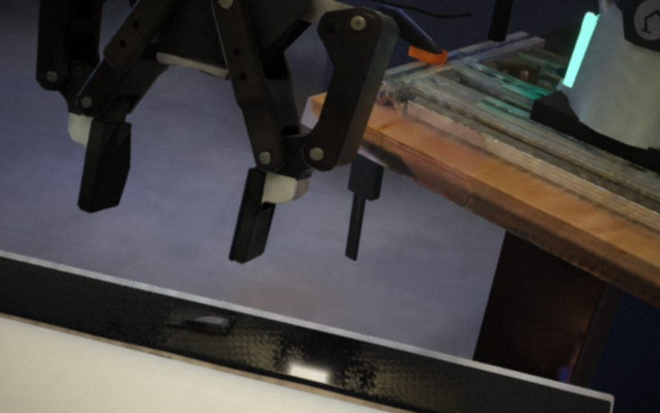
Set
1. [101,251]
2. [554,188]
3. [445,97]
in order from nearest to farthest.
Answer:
[554,188] < [445,97] < [101,251]

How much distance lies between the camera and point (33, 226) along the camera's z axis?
1.892m

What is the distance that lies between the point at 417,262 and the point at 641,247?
50.02 inches

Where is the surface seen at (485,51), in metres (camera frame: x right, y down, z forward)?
(0.187, -0.187, 0.996)

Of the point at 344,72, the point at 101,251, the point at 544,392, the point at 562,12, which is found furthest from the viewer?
the point at 562,12

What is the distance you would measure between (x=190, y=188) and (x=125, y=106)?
1.812 meters

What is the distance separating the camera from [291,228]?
6.634ft

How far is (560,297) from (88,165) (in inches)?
21.29

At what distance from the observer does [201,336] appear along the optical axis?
27.56 inches

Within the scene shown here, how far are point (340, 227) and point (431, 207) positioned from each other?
0.288 meters

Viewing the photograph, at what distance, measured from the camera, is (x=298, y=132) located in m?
0.321

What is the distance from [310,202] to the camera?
7.028 feet

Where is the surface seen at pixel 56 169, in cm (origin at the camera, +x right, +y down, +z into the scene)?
(-70.4, -9.6, 213.2)

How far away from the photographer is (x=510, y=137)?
787 mm

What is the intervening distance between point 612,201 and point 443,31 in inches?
60.14

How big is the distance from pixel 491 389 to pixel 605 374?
0.735 meters

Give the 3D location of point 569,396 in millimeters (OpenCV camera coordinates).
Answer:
(194, 153, 670)

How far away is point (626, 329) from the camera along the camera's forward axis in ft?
4.734

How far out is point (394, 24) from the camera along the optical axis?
0.995 ft

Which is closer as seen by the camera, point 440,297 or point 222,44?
point 222,44

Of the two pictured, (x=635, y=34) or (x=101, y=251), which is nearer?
(x=635, y=34)

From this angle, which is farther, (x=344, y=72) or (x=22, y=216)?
(x=22, y=216)

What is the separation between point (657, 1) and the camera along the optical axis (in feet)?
2.220
